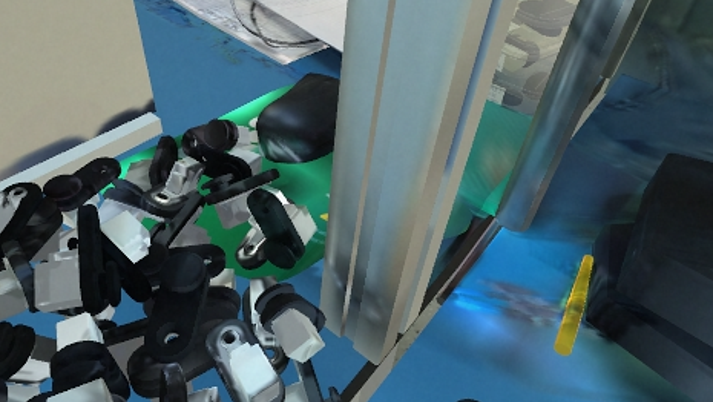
Is point (131, 283) more distant from the camera than 39 cm? Yes or no? -> No
Is point (213, 220) set back farther from the camera than point (252, 356)? Yes or no? -> Yes
Is it point (91, 105) or point (82, 249) that's farther from the camera? Tell me briefly. -> Point (91, 105) is farther.
